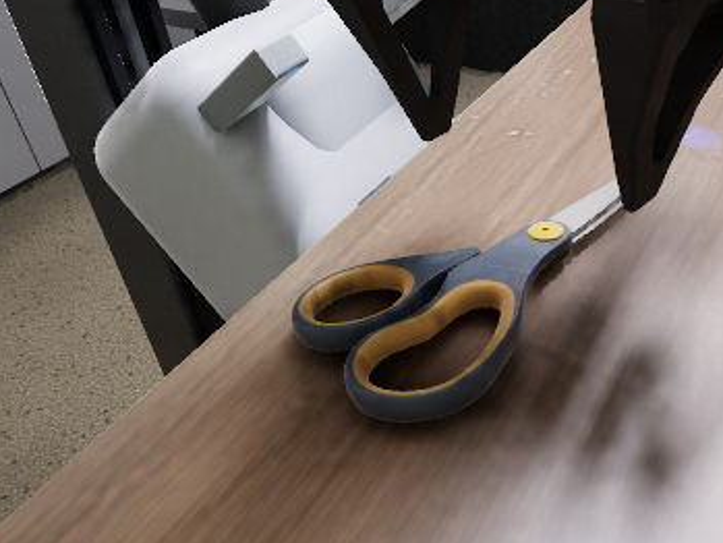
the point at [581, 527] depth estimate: 187 mm
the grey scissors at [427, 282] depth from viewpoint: 265 mm
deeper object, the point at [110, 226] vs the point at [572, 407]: The point at [110, 226]
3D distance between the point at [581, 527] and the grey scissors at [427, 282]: 106 mm
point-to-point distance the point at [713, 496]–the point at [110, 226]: 793 mm
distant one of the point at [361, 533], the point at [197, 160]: The point at [197, 160]
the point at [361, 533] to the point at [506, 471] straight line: 44 mm
